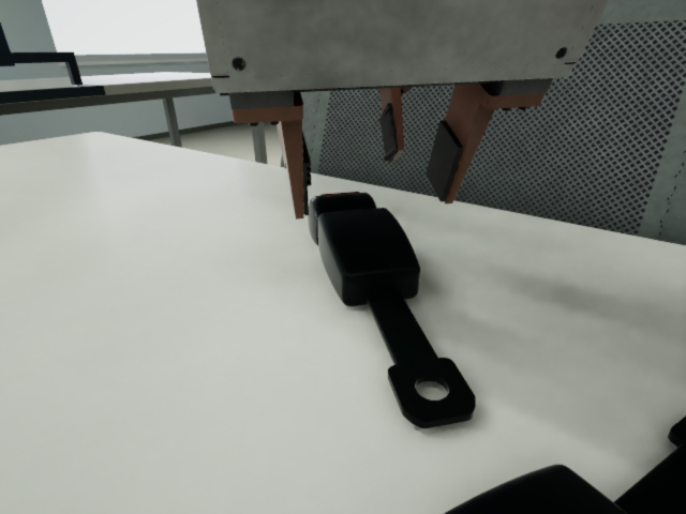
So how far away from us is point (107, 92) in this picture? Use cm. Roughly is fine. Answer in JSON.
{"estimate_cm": 128}
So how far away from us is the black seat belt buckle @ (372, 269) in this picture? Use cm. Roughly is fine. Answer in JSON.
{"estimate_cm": 22}
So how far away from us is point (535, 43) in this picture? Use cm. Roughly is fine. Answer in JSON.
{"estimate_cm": 15}
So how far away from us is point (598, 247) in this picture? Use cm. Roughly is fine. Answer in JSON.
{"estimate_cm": 29}
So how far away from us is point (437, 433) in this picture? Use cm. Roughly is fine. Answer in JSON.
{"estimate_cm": 15}
